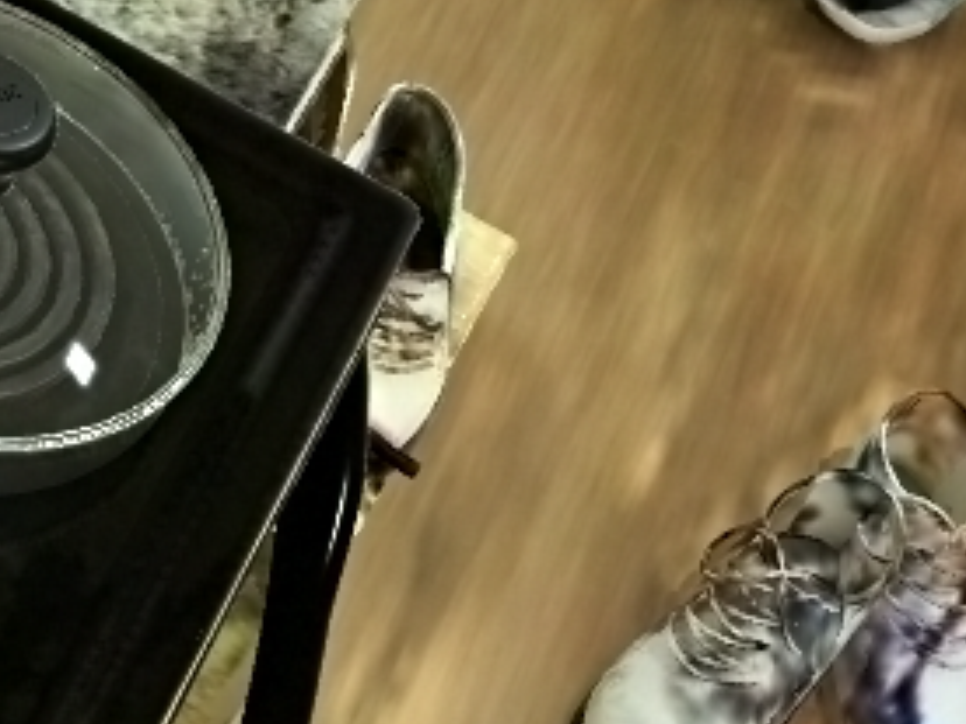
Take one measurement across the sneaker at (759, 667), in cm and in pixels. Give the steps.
Real size ≈ 9.9 cm
Opposite edges: (680, 601), (804, 704)
Size in the image = √((804 − 680)² + (704 − 601)²) = 161 px
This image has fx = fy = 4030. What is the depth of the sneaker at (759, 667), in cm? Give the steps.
Distance from the camera = focal length × real size ÷ size in the image = 4030 × 9.9 ÷ 161 = 247.8 cm
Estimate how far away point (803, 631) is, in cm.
253.0
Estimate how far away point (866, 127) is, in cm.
303.8
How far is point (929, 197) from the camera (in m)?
3.003
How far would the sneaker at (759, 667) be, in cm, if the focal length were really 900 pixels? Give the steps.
Distance from the camera = focal length × real size ÷ size in the image = 900 × 9.9 ÷ 161 = 55.3 cm
